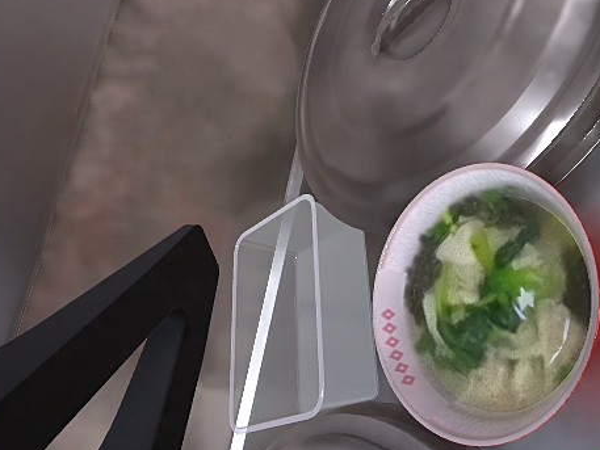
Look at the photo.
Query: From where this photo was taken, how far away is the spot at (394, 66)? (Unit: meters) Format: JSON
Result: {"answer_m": 0.463}
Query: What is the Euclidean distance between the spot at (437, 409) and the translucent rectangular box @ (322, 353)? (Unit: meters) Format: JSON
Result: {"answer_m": 0.147}
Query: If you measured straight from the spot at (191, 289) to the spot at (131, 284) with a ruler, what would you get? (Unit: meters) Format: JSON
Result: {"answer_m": 0.018}
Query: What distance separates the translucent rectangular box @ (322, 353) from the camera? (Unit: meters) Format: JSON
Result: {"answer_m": 0.456}
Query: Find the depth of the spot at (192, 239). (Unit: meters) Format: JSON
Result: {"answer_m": 0.097}
